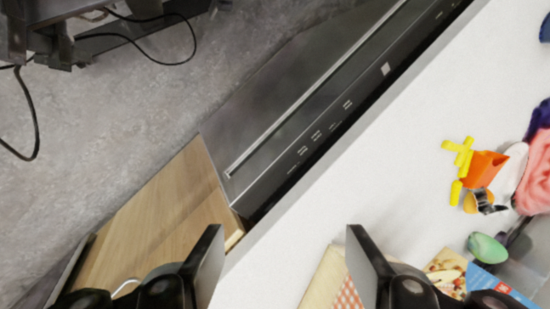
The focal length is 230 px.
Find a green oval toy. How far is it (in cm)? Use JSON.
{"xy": [476, 246], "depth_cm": 49.4}
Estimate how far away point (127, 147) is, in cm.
94.3
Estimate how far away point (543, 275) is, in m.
0.534
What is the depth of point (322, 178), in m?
0.288
